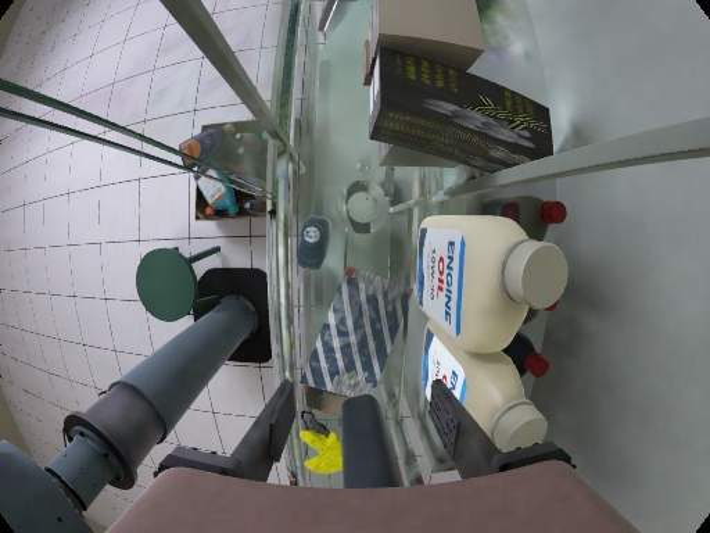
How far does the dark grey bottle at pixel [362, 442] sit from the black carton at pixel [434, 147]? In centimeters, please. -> Roughly 35.6 cm.
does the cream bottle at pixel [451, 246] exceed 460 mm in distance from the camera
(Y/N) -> N
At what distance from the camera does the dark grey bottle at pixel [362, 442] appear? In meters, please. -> Somewhere near 0.298 m.
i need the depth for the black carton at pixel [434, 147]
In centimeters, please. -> 33.3 cm or so.
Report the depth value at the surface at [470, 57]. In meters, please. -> That's 0.246 m.
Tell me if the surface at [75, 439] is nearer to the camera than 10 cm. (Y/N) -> N
